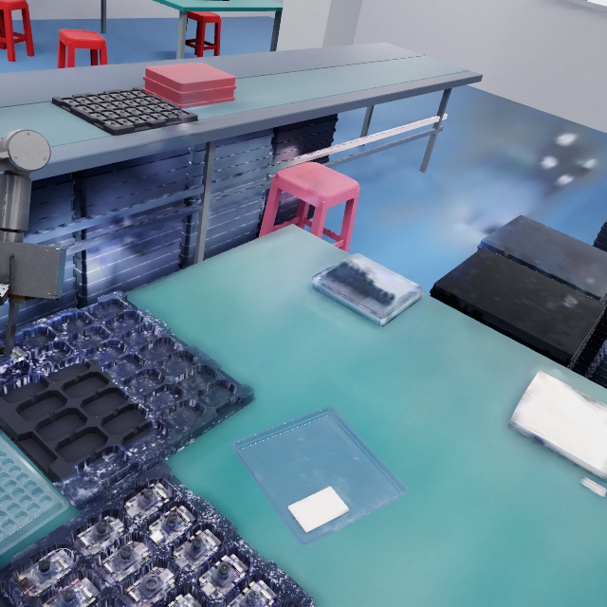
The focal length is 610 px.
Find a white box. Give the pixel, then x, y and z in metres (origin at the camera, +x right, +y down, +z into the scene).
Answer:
[574, 415], at (0.549, 0.228, 1.232)

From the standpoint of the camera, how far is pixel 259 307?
136.8cm

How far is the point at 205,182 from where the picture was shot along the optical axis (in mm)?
2702

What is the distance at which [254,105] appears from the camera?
105.99 inches

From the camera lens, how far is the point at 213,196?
282.0 cm

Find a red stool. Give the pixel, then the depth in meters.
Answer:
(296, 182), 2.822 meters

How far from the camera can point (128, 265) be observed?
2590 millimetres

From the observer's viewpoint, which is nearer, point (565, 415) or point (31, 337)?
point (31, 337)

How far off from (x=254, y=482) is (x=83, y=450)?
272 millimetres

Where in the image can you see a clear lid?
(307,467)

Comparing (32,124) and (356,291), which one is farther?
(32,124)

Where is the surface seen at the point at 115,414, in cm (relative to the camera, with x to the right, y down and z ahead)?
(-31.4, 18.6, 101.4)

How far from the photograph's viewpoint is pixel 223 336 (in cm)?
125.9

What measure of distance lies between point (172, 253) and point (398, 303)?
1.585 m

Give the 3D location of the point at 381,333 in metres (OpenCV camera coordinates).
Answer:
(0.177, 0.068, 1.374)

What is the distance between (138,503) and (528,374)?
0.885m

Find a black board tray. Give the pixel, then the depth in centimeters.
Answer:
(274,581), 81.2 centimeters

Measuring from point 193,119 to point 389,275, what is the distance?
1231mm

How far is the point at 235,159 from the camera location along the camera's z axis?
2829mm

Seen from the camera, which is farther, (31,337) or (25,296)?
(31,337)

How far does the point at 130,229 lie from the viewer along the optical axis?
8.125ft
